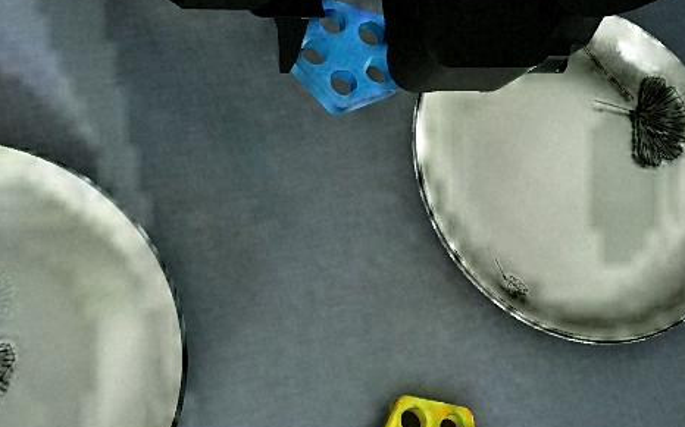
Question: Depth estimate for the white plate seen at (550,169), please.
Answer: That's 56.4 cm.

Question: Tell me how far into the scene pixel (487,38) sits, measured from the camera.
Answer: 37.0 cm or so.

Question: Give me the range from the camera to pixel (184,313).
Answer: It's about 49.1 cm away.

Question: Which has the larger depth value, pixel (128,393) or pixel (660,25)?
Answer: Pixel (660,25) lies farther out.

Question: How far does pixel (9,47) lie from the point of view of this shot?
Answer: Roughly 50.5 cm.

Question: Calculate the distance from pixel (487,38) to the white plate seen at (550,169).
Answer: Just about 20.6 cm.

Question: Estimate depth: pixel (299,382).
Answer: 49.7 cm or so.

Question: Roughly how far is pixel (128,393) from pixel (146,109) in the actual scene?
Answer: About 13.2 cm.

